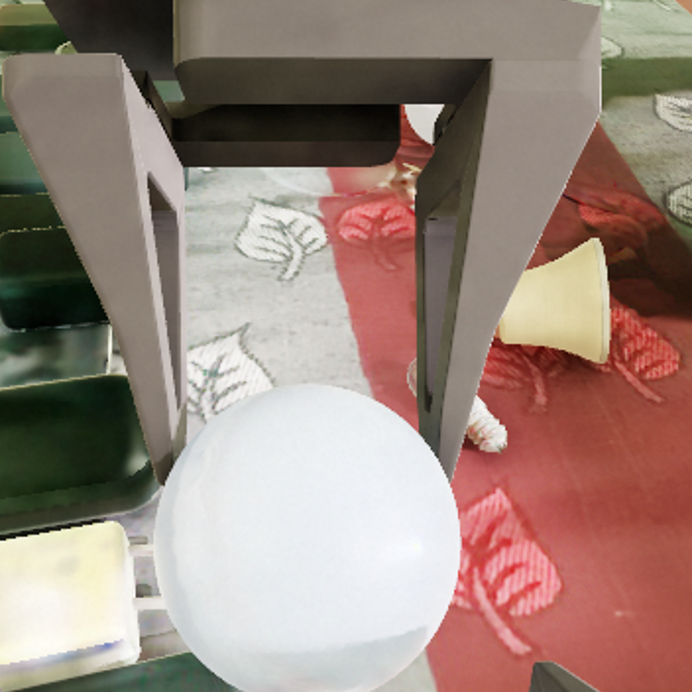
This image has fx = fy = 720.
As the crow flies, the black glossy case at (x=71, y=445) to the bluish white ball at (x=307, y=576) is 17 centimetres.
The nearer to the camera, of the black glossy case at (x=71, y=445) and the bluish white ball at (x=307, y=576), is the bluish white ball.
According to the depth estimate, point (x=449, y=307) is 14 centimetres from the camera.
